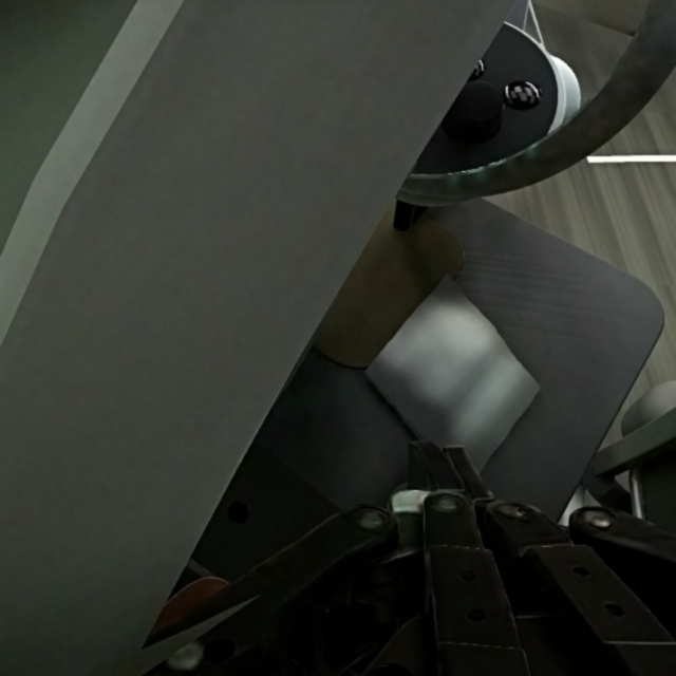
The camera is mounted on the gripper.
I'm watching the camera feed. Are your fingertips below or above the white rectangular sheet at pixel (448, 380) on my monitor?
below
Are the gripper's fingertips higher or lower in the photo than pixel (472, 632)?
higher
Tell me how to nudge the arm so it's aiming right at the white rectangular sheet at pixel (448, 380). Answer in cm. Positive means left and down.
(-0.7, -2.4)
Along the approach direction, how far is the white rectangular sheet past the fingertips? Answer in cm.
2.7
